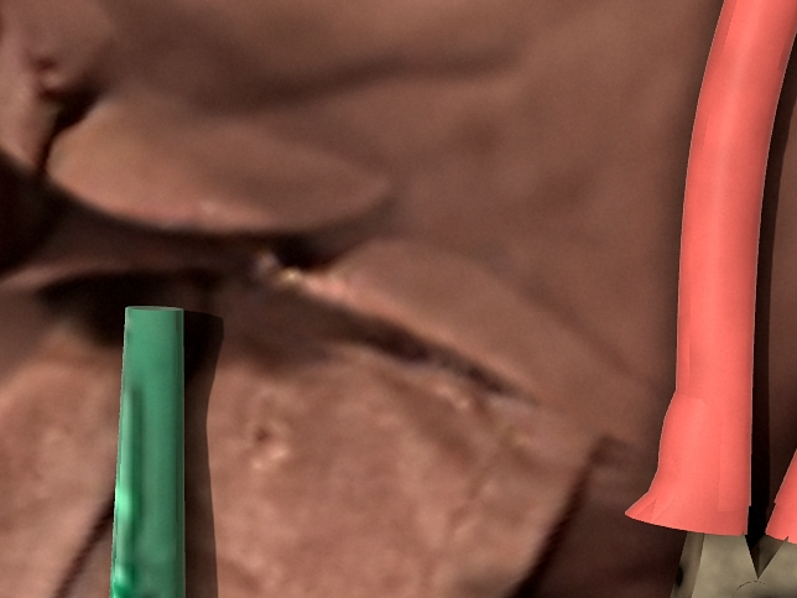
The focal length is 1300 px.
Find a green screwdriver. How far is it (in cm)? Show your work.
Pixel: (151, 373)
Opposite edges: (112, 549), (184, 549)
Size in the image = 184 - 112 = 72 px
Physical size ≈ 1.4 cm
Depth = focal length × physical size / size in the image = 1300 × 1.4 / 72 = 25.3 cm
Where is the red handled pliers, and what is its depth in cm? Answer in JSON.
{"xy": [689, 484], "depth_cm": 25.0}
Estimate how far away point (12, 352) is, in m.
0.254
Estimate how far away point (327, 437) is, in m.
0.258
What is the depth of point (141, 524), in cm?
24.7
